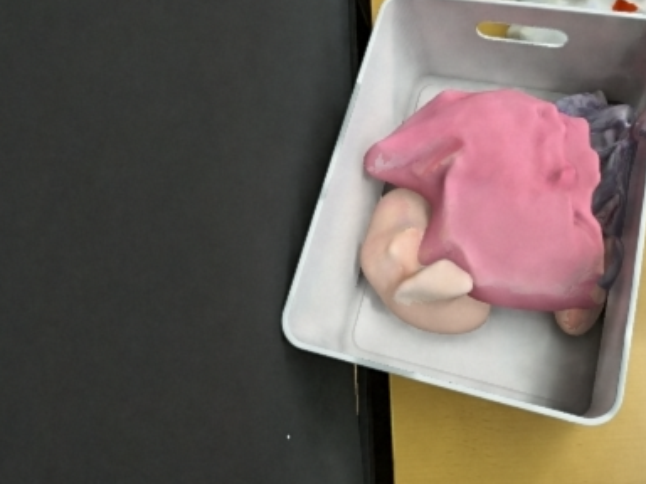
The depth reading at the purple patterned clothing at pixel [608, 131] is 626 mm.
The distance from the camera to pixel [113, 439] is 328 mm.
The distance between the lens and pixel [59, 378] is 294 mm.
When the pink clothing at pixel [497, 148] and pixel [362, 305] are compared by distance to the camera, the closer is the pink clothing at pixel [497, 148].
